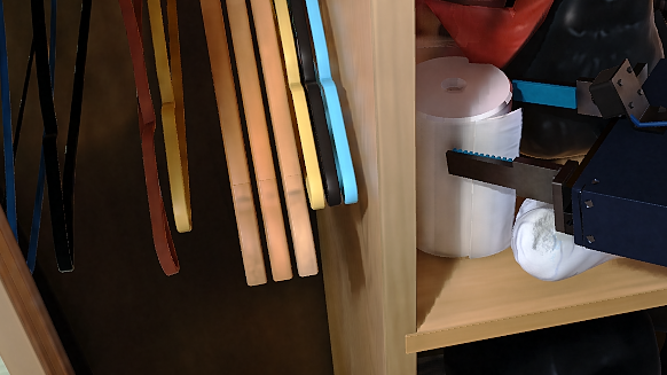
At what distance from the camera does the blue hanger at (7, 141) appear? In cm, please. Leave out the unit. 54.6
please estimate depth for the wooden hanger at (225, 87)
In cm, please. Leave out the unit. 57.0
How far off is the yellow hanger at (179, 197) from whoever took this picture? In cm, please. Leave out the unit. 52.7
If I'm looking through this camera, how far away is the dark red hanger at (124, 0)? In cm, please. Leave out the unit. 58.1
Let me know the depth of the black hanger at (67, 262). In cm, please. Leave out the unit. 51.5
Need the closer of the surface at (250, 72) and the surface at (633, 343) to the camera. surface at (250, 72)
distance camera the surface at (463, 7)
In cm, please. Leave out the unit. 59.3
